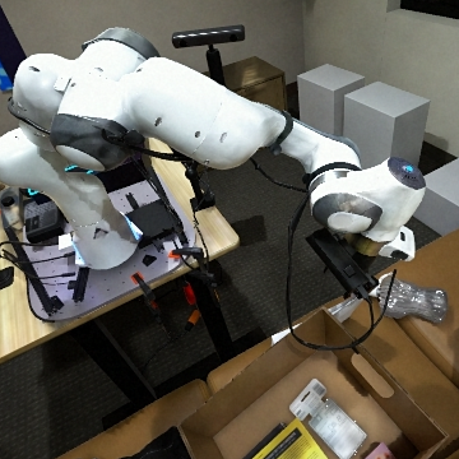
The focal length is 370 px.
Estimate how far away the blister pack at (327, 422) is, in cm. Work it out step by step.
Real size ≈ 8.6 cm
Opposite edges: (317, 434), (342, 408)
Size in pixels = √((342 − 317)² + (434 − 408)²) = 36 px
Depth = focal length × real size / size in pixels = 370 × 8.6 / 36 = 88.4 cm
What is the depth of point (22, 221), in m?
1.191
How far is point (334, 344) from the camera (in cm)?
92.5
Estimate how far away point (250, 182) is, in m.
2.482
